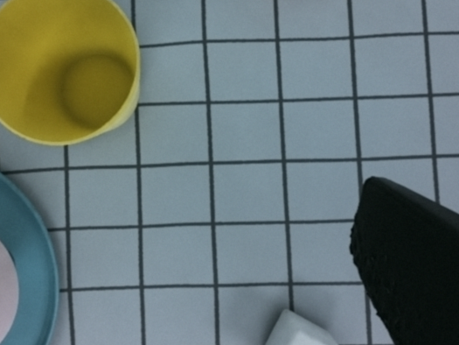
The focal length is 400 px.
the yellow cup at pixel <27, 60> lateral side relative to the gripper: left
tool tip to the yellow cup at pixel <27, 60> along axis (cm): 14.5
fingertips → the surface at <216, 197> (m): 0.173
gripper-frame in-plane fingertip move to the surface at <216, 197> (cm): 3.5 to the right, 8.9 down
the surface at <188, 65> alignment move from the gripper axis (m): 0.017 to the right, 0.012 down
